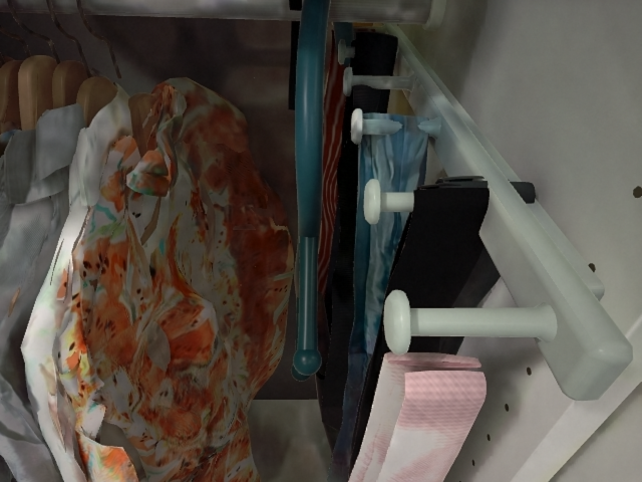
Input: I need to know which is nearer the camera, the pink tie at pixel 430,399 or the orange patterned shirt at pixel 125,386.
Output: Going with the pink tie.
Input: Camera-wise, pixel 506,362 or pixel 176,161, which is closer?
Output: Pixel 506,362, I think.
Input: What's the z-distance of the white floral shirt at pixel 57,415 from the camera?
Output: Roughly 12.3 inches from the viewpoint.
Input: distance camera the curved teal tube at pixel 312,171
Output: I'd say 10.8 inches.
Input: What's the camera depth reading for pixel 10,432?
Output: The depth is 11.7 inches.
